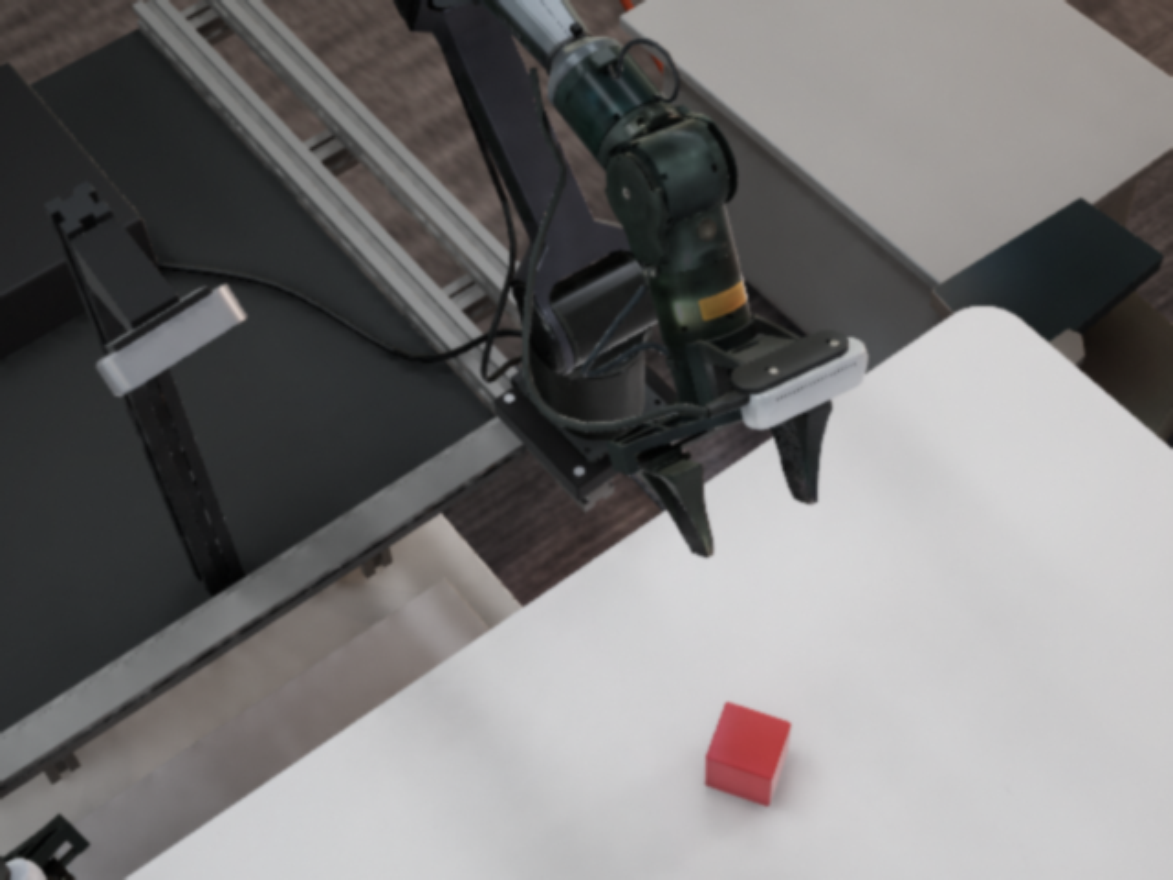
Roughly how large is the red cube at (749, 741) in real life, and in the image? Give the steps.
Physical size ≈ 6.5 cm
Edges: (732, 795), (760, 712)
Size in pixels = sqrt((760 - 732)^2 + (795 - 712)^2) = 88 px
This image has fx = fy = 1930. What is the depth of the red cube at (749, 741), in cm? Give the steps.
Distance = focal length * physical size / size in pixels = 1930 * 6.5 / 88 = 142.6 cm
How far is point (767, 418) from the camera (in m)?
1.12
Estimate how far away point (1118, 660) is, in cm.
145.1
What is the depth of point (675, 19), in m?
2.25
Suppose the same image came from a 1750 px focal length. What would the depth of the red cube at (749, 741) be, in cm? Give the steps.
Distance = focal length * physical size / size in pixels = 1750 * 6.5 / 88 = 129.3 cm
